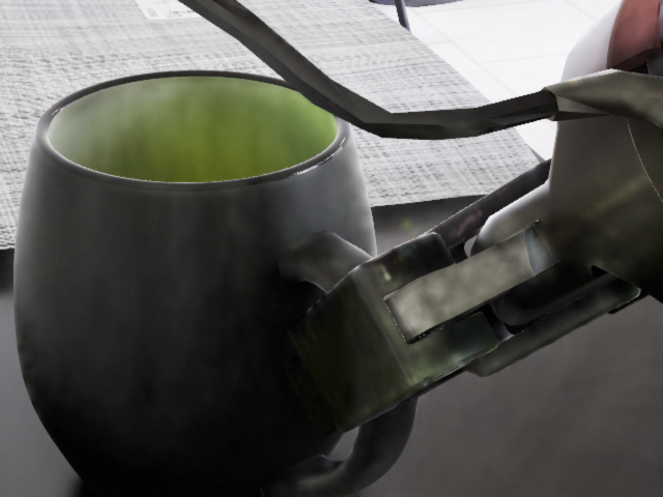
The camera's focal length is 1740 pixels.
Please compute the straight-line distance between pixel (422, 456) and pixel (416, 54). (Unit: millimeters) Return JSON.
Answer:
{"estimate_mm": 337}
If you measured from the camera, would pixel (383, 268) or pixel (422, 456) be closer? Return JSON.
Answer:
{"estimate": "pixel (383, 268)"}
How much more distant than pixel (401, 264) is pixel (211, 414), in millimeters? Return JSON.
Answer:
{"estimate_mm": 120}
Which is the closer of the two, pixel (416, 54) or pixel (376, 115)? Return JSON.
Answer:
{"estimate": "pixel (376, 115)"}
